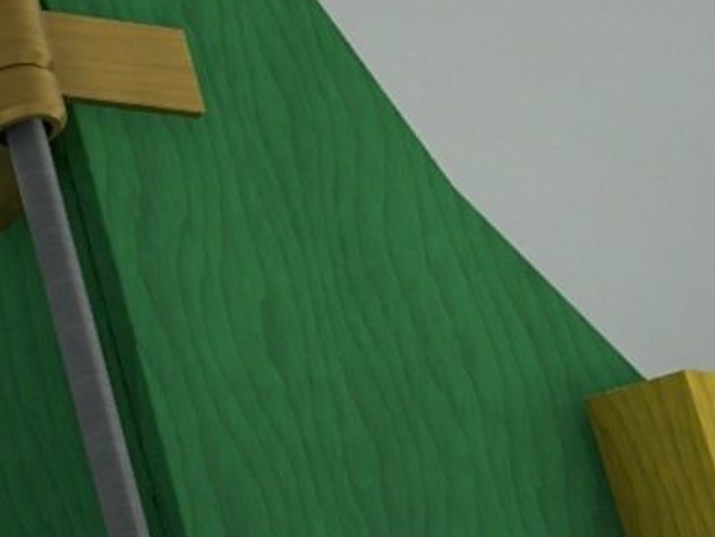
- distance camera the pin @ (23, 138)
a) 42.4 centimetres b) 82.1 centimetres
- b
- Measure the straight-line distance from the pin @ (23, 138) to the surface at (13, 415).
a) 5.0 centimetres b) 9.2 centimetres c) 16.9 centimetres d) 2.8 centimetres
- a
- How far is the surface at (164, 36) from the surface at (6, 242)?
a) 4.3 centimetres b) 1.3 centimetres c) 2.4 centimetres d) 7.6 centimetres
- a
